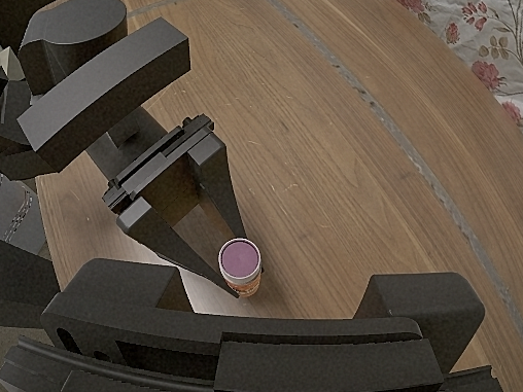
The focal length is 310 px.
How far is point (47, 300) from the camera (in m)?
0.560
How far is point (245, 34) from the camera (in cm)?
45.3
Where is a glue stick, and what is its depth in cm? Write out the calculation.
Location: (234, 262)
Edge pixels: (220, 268), (261, 268)
Size in the image = 261 − 220 = 41 px
Real size ≈ 2.5 cm
Distance = focal length × real size ÷ size in the image = 310 × 2.5 ÷ 41 = 18.9 cm
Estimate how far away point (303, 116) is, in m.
0.396
